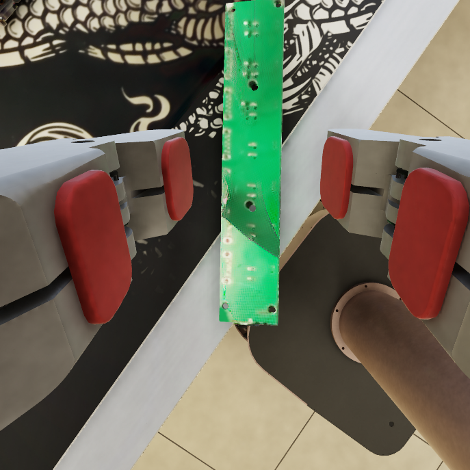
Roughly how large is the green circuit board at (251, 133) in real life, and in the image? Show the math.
Real size ≈ 16.0 cm
Edges: (248, 325), (254, 0)
Apparent size = √((254 - 248)² + (325 - 0)²) = 325 px
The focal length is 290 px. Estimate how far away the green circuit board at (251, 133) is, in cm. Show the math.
Distance = focal length × real size / apparent size = 290 × 16.0 / 325 = 14.3 cm
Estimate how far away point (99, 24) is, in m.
0.155
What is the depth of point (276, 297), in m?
0.137
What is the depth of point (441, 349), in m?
0.370
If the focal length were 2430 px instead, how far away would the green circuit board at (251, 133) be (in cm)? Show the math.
Distance = focal length × real size / apparent size = 2430 × 16.0 / 325 = 119.6 cm
